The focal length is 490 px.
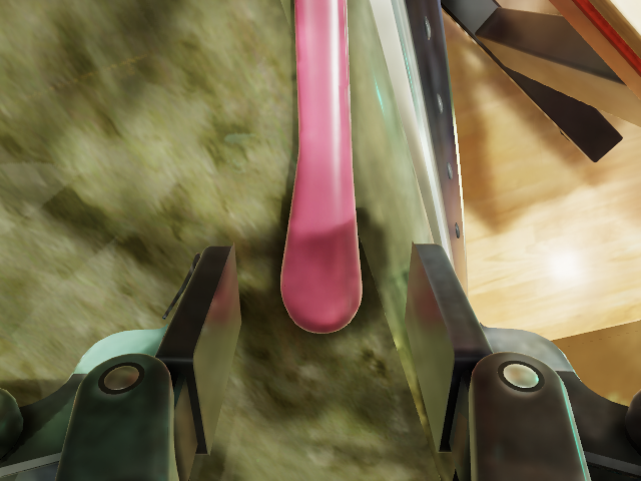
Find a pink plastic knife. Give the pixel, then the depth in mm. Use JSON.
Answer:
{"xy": [334, 262], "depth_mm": 128}

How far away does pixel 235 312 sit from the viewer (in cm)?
10.8

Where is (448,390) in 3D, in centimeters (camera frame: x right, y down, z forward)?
(2.0, 2.3, 7.7)

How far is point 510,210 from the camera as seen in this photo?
3.707 ft

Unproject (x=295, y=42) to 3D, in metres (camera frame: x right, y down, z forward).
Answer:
(-0.006, -0.045, 0.111)

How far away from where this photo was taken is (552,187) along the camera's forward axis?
1.103 metres

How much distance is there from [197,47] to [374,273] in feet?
0.247

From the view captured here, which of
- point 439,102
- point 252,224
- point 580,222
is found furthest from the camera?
point 580,222

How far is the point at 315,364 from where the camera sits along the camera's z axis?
159 millimetres

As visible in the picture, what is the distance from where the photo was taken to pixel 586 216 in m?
1.135

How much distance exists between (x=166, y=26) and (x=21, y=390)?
13.0cm

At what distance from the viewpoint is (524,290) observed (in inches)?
48.37

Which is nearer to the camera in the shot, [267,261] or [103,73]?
[103,73]

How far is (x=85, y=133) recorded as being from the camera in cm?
12.5

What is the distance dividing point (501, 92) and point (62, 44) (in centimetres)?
102.4

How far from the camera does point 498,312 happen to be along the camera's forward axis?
4.135 feet

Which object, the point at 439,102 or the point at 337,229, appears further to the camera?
the point at 439,102

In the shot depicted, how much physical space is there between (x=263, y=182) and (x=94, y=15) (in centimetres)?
5.4
